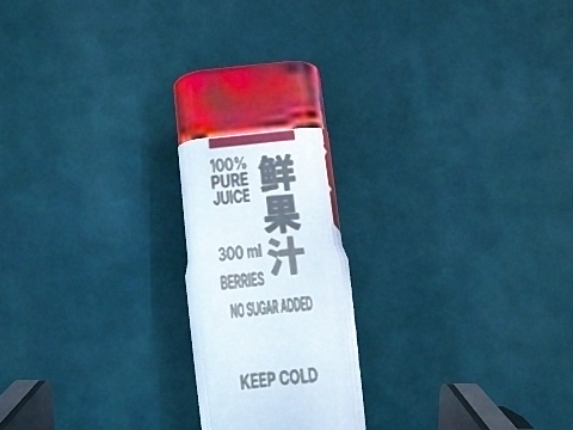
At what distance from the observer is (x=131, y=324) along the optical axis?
0.895 feet

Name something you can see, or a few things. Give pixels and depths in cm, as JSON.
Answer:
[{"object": "bottle", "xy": [277, 207], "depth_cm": 22.6}]

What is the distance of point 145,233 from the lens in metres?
0.280

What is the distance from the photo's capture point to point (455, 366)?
276 millimetres

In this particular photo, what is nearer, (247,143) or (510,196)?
(247,143)

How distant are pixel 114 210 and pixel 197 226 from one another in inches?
2.84

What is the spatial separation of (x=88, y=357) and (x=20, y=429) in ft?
0.510

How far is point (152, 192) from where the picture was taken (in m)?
0.283

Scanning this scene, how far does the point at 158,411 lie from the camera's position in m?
0.267

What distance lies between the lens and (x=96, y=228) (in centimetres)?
27.9

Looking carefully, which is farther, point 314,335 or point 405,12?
point 405,12

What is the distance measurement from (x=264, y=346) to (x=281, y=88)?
9.3 centimetres

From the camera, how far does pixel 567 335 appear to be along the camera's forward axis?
0.920 feet

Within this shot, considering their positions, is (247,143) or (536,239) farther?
(536,239)

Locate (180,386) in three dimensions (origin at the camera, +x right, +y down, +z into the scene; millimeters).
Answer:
(-45, 73, 269)

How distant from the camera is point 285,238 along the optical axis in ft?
0.737

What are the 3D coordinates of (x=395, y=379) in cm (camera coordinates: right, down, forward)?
(4.6, 7.0, 27.4)

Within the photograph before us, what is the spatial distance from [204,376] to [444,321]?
0.115m
